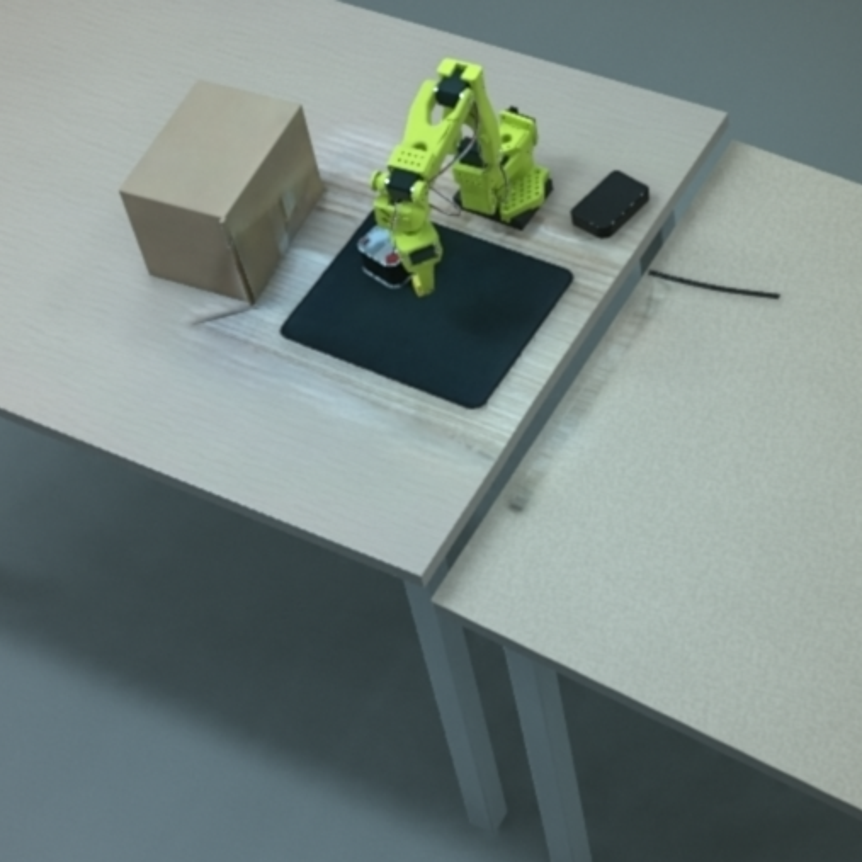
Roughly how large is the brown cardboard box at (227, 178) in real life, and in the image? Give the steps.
True size: about 26.5 cm
Opposite edges: (166, 280), (277, 98)
Size in pixels = sqrt((277 - 166)^2 + (280 - 98)^2) = 213 px
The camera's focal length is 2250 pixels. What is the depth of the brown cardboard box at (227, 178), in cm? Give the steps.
Distance from the camera = focal length * true size / size in pixels = 2250 * 26.5 / 213 = 279.9 cm
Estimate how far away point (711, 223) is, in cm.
280.6
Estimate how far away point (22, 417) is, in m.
2.72
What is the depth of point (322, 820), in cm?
317.7
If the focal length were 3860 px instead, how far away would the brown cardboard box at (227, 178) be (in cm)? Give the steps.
Distance from the camera = focal length * true size / size in pixels = 3860 * 26.5 / 213 = 480.2 cm
